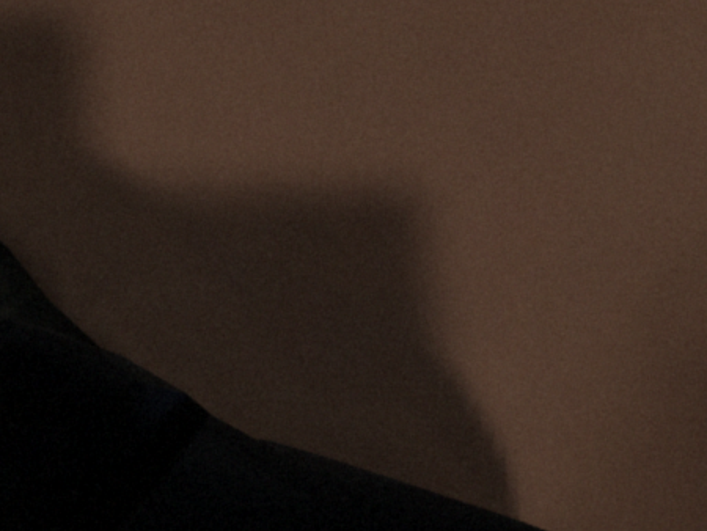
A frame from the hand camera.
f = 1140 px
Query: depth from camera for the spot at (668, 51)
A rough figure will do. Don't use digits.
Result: twenty-six centimetres
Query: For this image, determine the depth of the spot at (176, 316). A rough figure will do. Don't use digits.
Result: twenty-four centimetres
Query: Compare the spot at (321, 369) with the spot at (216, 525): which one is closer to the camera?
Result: the spot at (216, 525)
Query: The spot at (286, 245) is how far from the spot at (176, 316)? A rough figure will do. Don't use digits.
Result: three centimetres
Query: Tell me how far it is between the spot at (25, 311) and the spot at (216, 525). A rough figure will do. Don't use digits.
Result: fourteen centimetres
